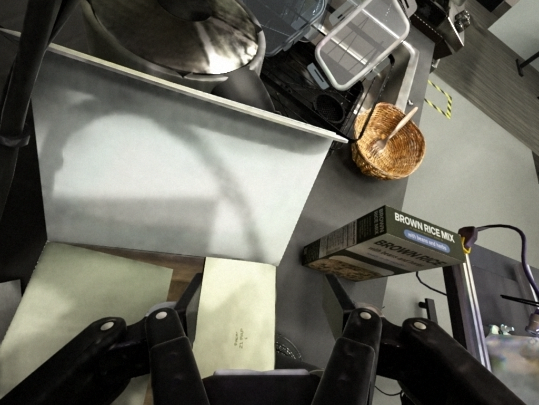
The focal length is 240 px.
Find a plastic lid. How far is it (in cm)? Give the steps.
Location: (369, 31)
Edge pixels: (339, 6), (389, 61)
Size in pixels = √((389 − 339)² + (61 − 6)²) = 74 px
True size ≈ 14.5 cm
Depth = focal length × true size ÷ size in pixels = 240 × 14.5 ÷ 74 = 47.0 cm
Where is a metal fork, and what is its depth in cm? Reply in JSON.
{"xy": [382, 143], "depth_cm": 55.4}
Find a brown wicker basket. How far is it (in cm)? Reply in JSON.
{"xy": [386, 125], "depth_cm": 58.8}
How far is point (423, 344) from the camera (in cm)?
8.3
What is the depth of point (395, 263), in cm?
28.8
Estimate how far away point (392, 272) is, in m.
0.320
